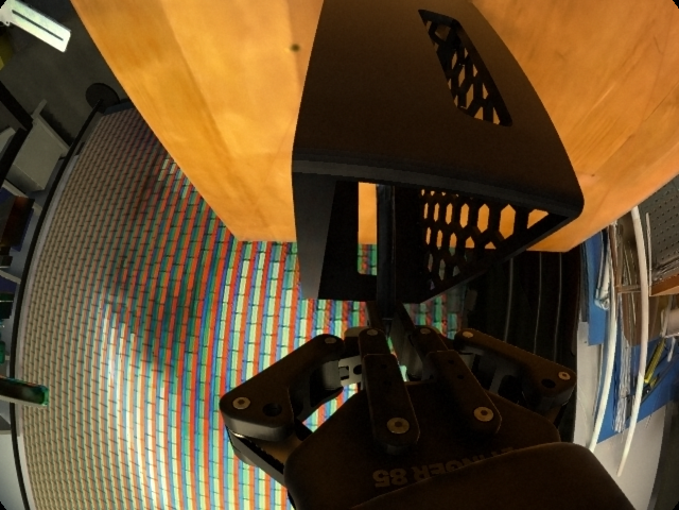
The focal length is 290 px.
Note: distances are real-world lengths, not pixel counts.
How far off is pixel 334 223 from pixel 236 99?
0.12 m

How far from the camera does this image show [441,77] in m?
0.07

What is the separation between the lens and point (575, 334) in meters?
0.48

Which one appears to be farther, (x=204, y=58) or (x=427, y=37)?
(x=204, y=58)

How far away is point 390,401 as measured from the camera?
2.91 inches

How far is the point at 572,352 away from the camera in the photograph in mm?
476

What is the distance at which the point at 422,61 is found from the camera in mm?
69

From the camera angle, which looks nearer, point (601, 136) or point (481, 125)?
point (481, 125)

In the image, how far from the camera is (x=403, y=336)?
0.429 feet

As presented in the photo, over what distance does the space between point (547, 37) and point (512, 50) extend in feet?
0.09

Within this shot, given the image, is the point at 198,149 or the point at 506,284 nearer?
the point at 198,149

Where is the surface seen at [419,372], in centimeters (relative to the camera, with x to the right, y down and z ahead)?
(3.6, 5.3, 12.0)

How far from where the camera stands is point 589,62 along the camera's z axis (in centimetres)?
11.2

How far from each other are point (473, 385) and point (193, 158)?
287mm

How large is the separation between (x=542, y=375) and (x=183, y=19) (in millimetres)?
254

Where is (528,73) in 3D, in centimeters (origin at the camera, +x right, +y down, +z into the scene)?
(12.9, -12.4, 14.0)

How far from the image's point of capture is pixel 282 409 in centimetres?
7.5
